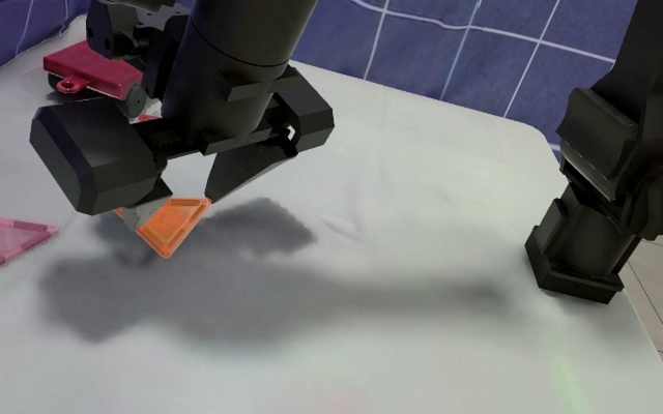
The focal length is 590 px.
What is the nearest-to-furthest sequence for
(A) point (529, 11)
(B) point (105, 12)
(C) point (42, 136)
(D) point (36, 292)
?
(C) point (42, 136)
(B) point (105, 12)
(D) point (36, 292)
(A) point (529, 11)

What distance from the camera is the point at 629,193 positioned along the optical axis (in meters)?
0.411

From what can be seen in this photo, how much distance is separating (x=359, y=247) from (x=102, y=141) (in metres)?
0.233

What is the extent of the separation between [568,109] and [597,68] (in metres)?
0.387

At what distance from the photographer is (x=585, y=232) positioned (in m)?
0.461

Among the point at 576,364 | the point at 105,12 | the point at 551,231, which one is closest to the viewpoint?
the point at 105,12

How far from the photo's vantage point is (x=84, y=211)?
11.72 inches

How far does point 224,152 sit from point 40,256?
0.136 meters

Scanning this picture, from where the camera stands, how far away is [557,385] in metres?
0.402

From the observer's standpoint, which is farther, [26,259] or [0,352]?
[26,259]

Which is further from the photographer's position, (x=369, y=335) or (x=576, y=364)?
(x=576, y=364)

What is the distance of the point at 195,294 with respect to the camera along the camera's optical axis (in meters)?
0.387

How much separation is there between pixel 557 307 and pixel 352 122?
0.980 feet

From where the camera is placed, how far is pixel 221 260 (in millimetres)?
420

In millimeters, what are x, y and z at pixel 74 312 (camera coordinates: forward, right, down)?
(351, -153, 62)

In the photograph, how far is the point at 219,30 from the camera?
0.288m

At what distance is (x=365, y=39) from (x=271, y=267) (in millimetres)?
408

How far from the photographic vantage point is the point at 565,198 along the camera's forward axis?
48.0 cm

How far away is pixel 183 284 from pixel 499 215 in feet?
1.044

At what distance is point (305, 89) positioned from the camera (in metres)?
0.407

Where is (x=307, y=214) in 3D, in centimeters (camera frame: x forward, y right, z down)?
(49.2, -2.0, 0.6)

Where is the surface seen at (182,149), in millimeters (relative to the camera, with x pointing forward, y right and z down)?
(337, -85, -33)

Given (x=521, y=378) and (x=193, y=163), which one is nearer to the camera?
(x=521, y=378)
